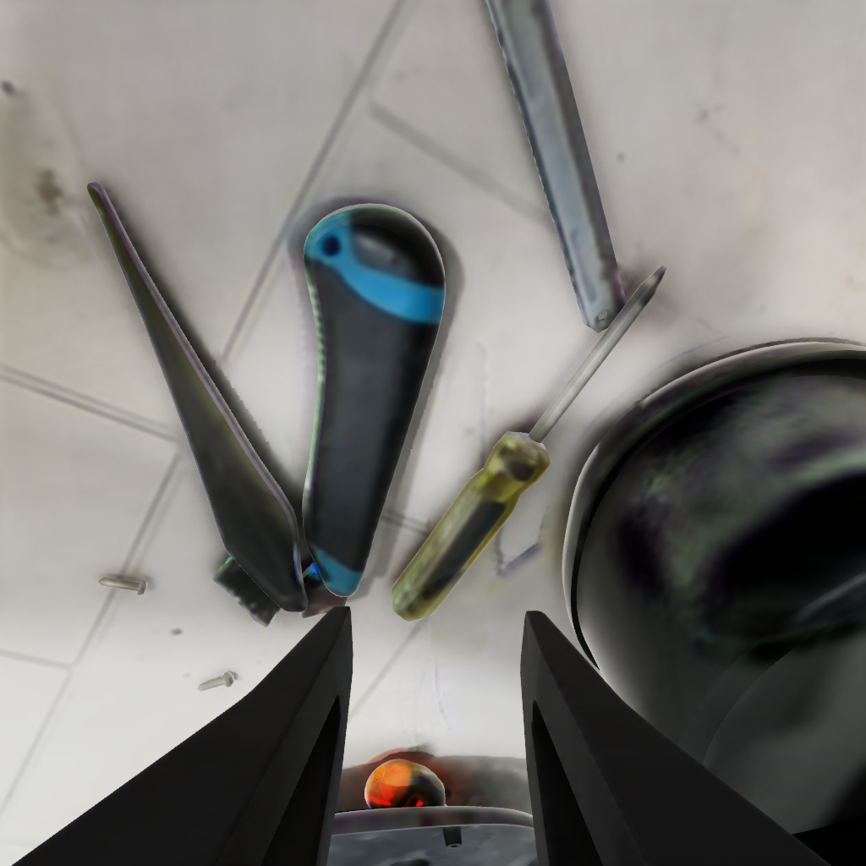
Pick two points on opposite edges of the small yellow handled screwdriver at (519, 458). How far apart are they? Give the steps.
True span ≈ 15.7 cm
Edge pixels: (400, 617), (663, 266)
Span in the image = √((663 - 400)² + (617 - 266)²) = 439 px
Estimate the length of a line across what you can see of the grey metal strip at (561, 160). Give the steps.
True span ≈ 1.5 cm
Edge pixels: (537, 168), (588, 152)
Span in the image = √((588 - 537)² + (168 - 152)²) = 53 px
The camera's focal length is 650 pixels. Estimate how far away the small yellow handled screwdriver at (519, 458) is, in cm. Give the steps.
Distance = focal length · true span / span in the image = 650 · 15.7 / 439 = 23.2 cm
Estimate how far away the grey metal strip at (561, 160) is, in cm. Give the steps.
Distance = focal length · true span / span in the image = 650 · 1.5 / 53 = 18.4 cm
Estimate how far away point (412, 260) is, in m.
0.184
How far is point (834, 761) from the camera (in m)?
0.202
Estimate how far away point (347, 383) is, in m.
0.202
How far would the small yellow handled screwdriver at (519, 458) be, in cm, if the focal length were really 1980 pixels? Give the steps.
Distance = focal length · true span / span in the image = 1980 · 15.7 / 439 = 70.8 cm
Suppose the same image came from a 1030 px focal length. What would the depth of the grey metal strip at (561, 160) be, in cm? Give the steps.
Distance = focal length · true span / span in the image = 1030 · 1.5 / 53 = 29.2 cm
